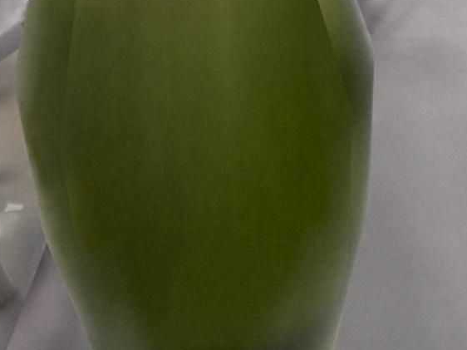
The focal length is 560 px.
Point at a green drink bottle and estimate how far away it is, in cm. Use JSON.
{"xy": [233, 273], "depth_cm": 8.1}
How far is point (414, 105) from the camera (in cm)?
32.9
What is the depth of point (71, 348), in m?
0.238
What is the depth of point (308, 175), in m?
0.075
